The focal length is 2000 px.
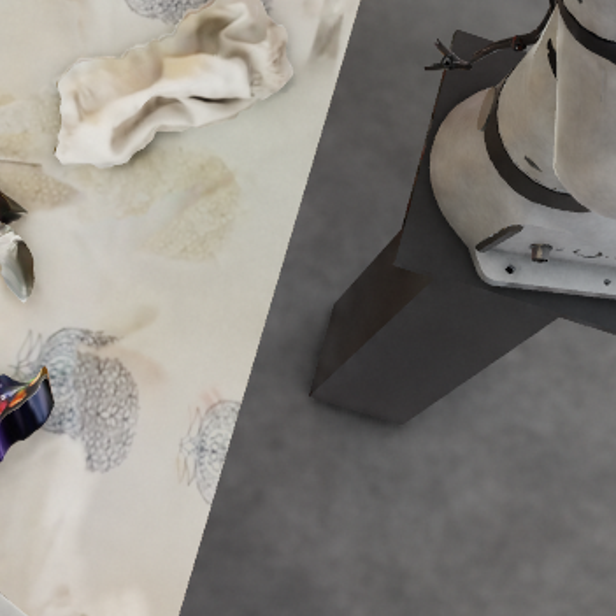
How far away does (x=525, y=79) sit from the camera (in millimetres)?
1363

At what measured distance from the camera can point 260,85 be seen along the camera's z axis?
5.057ft

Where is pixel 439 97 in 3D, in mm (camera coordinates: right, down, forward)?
(104, -166, 1573)

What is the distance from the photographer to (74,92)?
1.52 metres

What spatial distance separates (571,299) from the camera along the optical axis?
1.56 metres

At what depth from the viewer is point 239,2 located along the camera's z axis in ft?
5.06

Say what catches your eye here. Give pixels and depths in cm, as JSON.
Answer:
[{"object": "white cloth rag", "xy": [132, 92], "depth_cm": 149.7}]

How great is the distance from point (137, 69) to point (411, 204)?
0.772ft

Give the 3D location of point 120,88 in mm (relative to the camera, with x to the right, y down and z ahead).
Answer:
(-142, -165, 1504)

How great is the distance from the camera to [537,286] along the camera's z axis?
1.55 meters

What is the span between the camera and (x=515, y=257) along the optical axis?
1545 millimetres

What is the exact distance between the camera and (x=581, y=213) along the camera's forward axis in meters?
1.46
